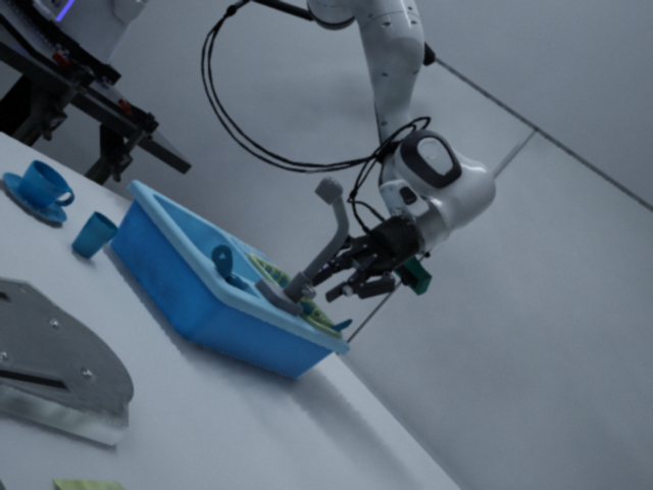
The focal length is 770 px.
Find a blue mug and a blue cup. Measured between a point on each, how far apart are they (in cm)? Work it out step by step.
Blue mug: at (38, 186), depth ≈ 99.6 cm
Blue cup: at (98, 233), depth ≈ 98.7 cm
Gap in the image plane ≈ 10.1 cm
Depth gap = 99.6 - 98.7 = 0.9 cm
Straight-line distance = √(gap in the image plane² + depth gap²) = √(10.1² + 0.9²) = 10.1 cm
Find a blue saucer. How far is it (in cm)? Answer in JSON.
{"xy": [11, 185], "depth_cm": 101.4}
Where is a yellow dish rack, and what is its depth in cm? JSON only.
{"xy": [325, 322], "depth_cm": 127.7}
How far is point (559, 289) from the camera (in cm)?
158.5
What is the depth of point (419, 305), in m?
1.71
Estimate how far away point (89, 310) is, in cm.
86.1
